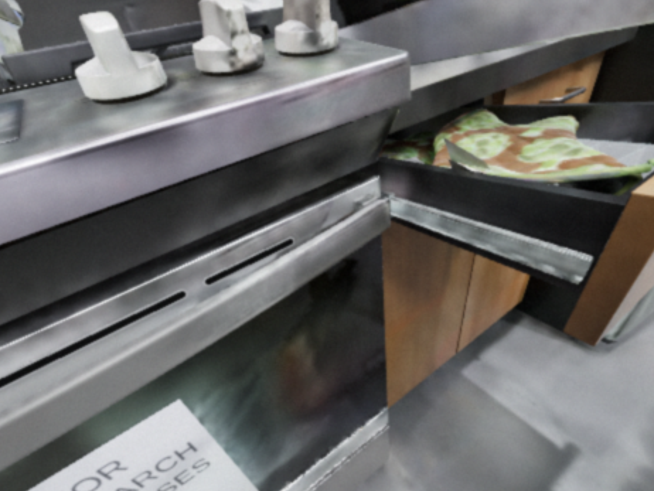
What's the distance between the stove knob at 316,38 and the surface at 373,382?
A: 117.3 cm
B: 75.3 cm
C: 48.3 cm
C
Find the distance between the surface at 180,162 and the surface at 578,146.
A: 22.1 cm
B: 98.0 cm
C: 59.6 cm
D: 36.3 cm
D
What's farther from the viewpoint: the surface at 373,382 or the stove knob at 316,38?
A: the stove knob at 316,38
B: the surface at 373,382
B
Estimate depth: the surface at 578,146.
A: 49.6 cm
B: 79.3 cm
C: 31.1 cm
C
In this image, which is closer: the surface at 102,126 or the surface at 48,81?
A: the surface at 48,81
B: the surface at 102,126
B
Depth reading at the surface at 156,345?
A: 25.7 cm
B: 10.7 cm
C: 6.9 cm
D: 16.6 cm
D
